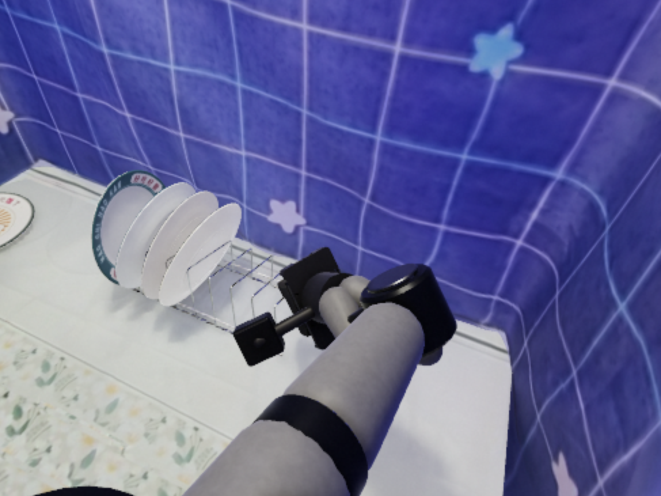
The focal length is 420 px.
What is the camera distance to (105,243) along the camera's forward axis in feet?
2.00

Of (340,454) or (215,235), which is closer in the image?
(340,454)

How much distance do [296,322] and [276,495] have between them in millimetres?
275

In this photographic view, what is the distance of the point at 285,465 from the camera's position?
0.19 metres

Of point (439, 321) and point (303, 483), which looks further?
point (439, 321)

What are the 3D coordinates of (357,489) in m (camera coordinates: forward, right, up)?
(0.209, 0.013, -0.114)

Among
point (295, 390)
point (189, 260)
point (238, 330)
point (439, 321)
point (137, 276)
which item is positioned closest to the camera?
point (295, 390)

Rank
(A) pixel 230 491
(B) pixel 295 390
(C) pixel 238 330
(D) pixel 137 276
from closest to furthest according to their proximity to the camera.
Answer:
(A) pixel 230 491, (B) pixel 295 390, (C) pixel 238 330, (D) pixel 137 276

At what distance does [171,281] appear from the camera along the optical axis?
1.877ft

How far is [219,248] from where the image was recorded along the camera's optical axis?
64.7 cm

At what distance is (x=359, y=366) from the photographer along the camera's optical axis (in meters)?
0.25

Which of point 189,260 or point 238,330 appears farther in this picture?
point 189,260

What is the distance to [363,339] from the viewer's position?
272mm

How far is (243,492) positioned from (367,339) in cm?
12.1

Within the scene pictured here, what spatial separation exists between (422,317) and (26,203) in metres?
0.82

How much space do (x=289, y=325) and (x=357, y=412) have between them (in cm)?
22.9

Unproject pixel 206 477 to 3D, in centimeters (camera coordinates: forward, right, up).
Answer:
(18.5, -5.3, -9.7)

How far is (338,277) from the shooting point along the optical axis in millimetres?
448

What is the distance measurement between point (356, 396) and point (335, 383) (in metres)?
0.01

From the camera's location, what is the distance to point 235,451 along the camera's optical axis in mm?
195

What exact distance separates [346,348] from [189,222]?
0.41 metres

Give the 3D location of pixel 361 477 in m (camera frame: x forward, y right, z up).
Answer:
(0.213, 0.015, -0.110)

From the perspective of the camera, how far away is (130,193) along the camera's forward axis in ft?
2.12
